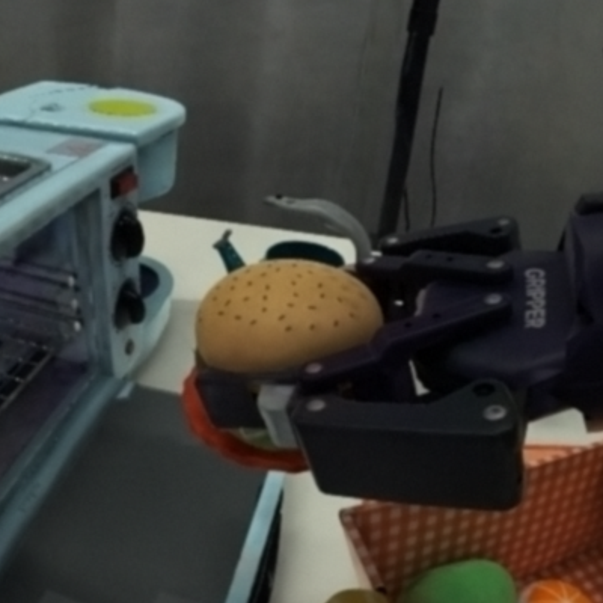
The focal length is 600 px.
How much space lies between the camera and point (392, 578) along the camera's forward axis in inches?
11.54

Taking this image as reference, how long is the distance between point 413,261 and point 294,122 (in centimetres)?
68.2

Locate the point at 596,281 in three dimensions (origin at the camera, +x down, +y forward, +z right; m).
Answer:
(-0.005, 0.148, 0.079)

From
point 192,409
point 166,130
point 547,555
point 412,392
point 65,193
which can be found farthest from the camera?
point 166,130

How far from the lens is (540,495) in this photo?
0.311 m

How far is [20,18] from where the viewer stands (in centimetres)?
93.2

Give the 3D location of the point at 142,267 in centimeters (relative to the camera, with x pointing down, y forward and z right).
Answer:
(-3.2, 57.0, -15.4)

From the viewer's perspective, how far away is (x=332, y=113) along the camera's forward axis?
2.692 feet

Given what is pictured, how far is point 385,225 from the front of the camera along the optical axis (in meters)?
0.760

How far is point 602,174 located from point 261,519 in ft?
2.294

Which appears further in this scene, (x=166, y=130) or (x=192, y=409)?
(x=166, y=130)

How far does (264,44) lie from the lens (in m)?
0.806

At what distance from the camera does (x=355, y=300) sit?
20.3 cm

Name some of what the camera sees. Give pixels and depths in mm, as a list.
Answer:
- grey curved handle (317,207): 515 mm
- light blue toaster oven (18,519): 308 mm

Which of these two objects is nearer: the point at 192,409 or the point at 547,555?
the point at 192,409

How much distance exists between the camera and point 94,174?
13.54 inches

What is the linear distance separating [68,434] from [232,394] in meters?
0.233

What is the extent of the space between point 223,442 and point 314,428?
66 mm
